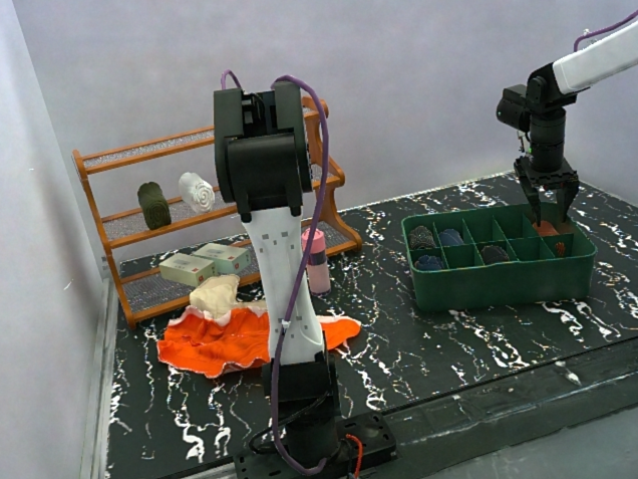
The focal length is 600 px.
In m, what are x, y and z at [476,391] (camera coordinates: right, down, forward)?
(0.223, 0.213, 0.840)

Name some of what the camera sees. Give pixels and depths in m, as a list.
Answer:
- olive green rolled cloth (147, 194): 1.118 m
- orange cloth (190, 335): 1.061 m
- dark rolled cloth (419, 240): 1.114 m
- wooden rack (142, 288): 1.202 m
- small pale green box (230, 261): 1.190 m

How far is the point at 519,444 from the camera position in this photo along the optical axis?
74.2cm

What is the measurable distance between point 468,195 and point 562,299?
51.1cm

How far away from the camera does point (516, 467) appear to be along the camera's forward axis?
711mm

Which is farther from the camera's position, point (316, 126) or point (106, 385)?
point (316, 126)

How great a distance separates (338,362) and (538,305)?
0.353m

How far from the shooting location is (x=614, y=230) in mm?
1204

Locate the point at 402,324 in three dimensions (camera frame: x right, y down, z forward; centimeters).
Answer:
(14.1, 14.4, 100.4)

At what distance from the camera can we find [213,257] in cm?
121.3

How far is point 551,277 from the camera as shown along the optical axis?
3.221 feet

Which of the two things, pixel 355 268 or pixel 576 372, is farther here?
pixel 355 268

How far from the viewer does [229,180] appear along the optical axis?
58.8cm

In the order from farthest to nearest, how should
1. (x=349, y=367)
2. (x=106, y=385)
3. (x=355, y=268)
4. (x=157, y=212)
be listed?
1. (x=355, y=268)
2. (x=157, y=212)
3. (x=106, y=385)
4. (x=349, y=367)

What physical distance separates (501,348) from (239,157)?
0.546 metres

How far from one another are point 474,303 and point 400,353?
0.172 m

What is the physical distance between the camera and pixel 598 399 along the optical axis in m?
0.790

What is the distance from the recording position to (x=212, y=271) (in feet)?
3.924
